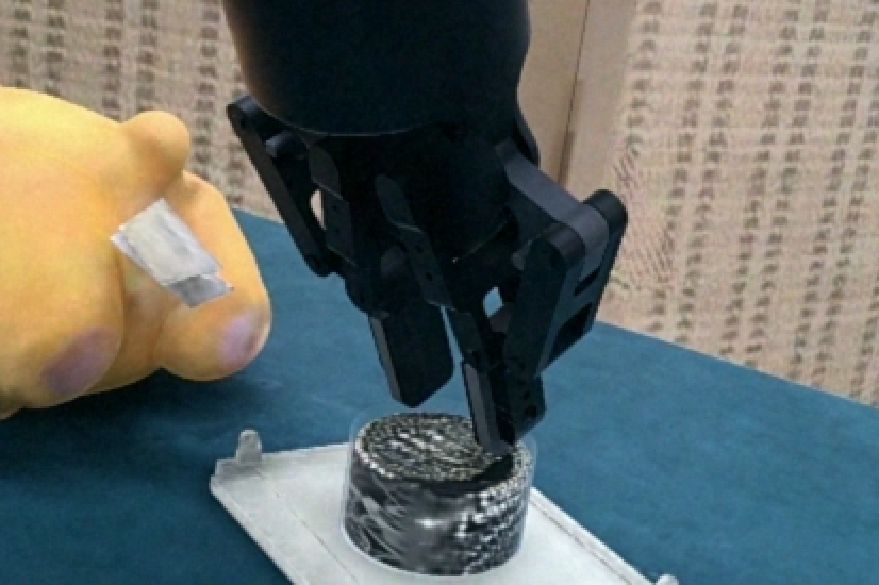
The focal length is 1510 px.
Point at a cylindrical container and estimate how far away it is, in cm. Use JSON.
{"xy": [396, 509], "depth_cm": 44.4}
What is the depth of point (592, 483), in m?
0.541
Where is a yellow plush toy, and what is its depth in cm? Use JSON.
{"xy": [15, 186], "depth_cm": 46.4}
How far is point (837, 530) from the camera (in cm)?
53.8
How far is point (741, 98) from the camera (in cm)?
91.8
